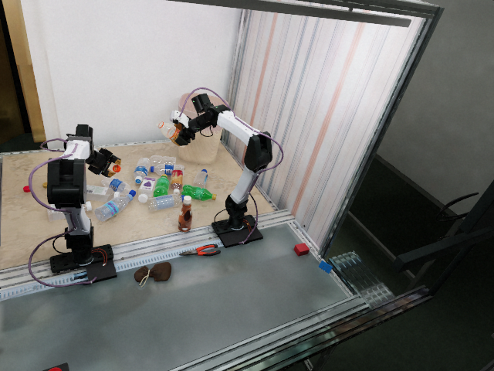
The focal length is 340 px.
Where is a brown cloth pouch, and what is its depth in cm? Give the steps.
Pixel: (164, 271)
Opposite edges: (135, 278), (171, 269)
Apparent size = sqrt((171 - 135)**2 + (278 - 269)**2) = 37 px
Physical size ~ 12.8 cm
Depth = focal length * physical size / apparent size = 340 * 12.8 / 37 = 117.6 cm
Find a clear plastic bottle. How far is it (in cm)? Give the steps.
Pixel: (165, 128)
Opposite edges: (157, 122), (175, 135)
Apparent size = sqrt((175 - 157)**2 + (135 - 122)**2) = 22 px
Physical size ~ 9.1 cm
Depth = focal length * physical size / apparent size = 340 * 9.1 / 22 = 140.6 cm
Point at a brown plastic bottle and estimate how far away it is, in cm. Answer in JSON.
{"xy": [184, 218], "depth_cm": 139.3}
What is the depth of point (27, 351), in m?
0.964
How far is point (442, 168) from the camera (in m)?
2.057
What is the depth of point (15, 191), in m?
1.448
